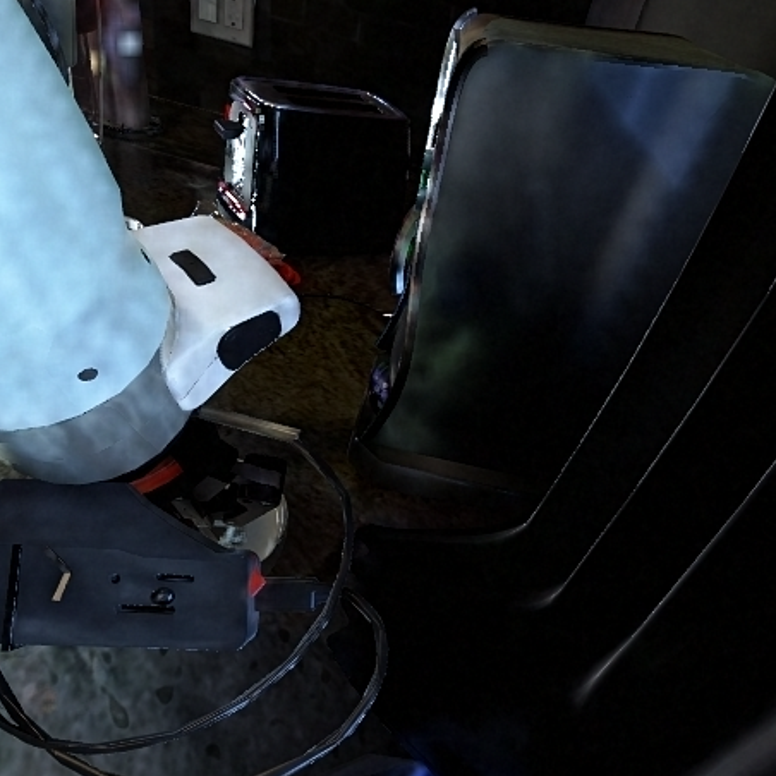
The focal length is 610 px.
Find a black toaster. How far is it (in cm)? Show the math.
Position in the image: (345, 194)
Endpoints: (221, 162), (406, 180)
Apparent size = √((406 - 221)² + (180 - 162)²) = 186 px
Real size ≈ 26.0 cm
Distance from the camera = focal length × real size / apparent size = 610 × 26.0 / 186 = 85.3 cm
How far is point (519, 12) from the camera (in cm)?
112.9
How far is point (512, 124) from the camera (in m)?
0.365
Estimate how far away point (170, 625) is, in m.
0.219
